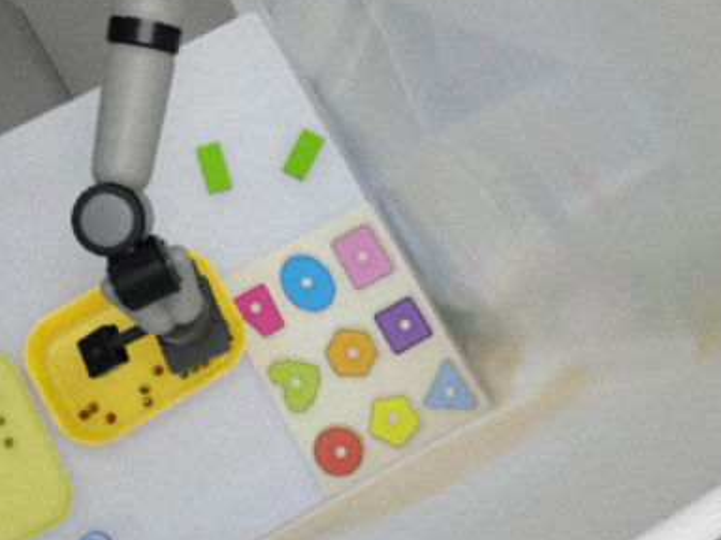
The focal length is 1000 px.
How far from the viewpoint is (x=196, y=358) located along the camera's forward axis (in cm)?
96.8

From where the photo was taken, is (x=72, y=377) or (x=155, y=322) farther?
(x=72, y=377)

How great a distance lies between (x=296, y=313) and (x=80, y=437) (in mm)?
285

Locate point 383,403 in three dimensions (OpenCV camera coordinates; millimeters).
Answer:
(24, 153, 1167)

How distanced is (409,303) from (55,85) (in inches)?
35.27

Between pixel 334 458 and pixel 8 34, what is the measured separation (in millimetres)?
1054

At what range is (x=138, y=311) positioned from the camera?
2.910ft

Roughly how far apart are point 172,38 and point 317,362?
46.6 centimetres

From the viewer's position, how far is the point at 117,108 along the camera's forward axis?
82.0cm

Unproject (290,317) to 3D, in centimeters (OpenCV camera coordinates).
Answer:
(-8.2, 5.5, 117.0)

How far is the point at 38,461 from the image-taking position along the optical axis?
110.2cm

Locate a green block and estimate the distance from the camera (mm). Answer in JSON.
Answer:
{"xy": [300, 160], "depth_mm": 1195}

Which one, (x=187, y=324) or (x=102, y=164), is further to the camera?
(x=187, y=324)

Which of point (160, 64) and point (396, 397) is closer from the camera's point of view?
point (160, 64)

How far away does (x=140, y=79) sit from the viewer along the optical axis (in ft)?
2.683

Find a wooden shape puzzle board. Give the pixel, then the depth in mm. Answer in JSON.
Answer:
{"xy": [345, 396], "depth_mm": 1164}

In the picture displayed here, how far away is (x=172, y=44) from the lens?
83.0 centimetres

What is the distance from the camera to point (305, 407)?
1.153m

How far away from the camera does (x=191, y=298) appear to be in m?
0.904
